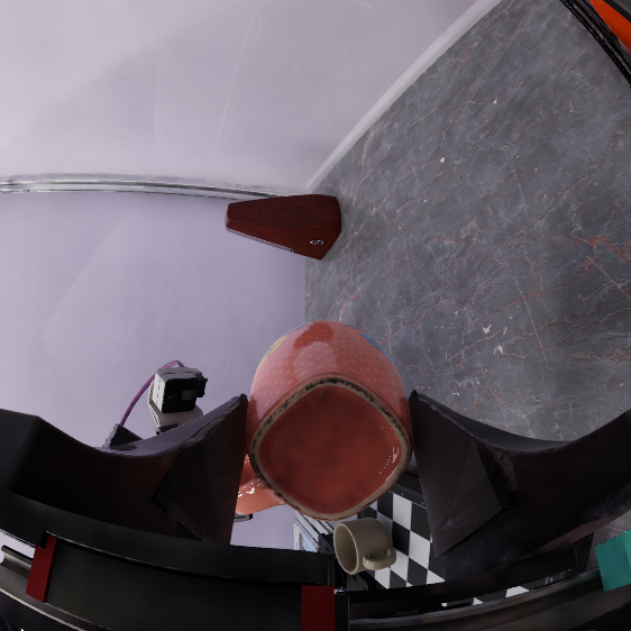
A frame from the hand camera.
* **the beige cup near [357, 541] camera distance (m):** 0.327
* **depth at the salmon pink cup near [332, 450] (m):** 0.113
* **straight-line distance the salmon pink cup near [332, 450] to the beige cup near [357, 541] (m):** 0.295
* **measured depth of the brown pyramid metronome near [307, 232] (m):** 0.613
